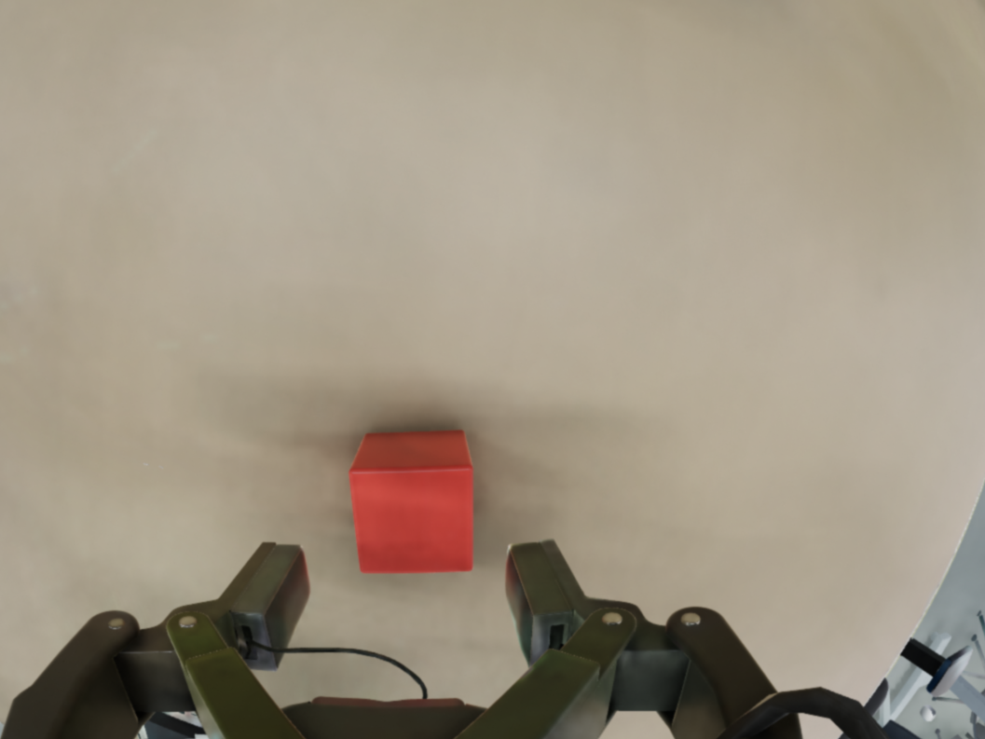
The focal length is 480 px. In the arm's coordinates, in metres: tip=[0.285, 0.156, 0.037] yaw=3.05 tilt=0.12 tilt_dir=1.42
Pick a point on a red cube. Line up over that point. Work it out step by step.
Red cube: pixel (420, 526)
Spot straight below the gripper: (410, 528)
Error right in the picture ≈ 0.005 m
Error up in the picture ≈ 0.001 m
Picture right, in the arm's axes = (cos(yaw), sin(yaw)) = (cos(3.05), sin(3.05)) = (-0.996, 0.091)
Picture up, in the arm's axes = (-sin(yaw), cos(yaw)) = (-0.091, -0.996)
Move = error right * picture right + error up * picture up = 0.005 * (-0.996, 0.091) + 0.001 * (-0.091, -0.996) = (-0.005, -0.001) m
New position = tip + move = (0.285, 0.156) + (-0.005, -0.001) = (0.280, 0.155) m
Length of the move = sqrt((-0.005)^2 + (-0.001)^2) = 0.005 m
Already lined up (within 0.02 m)? 0.005 < 0.02, so yes
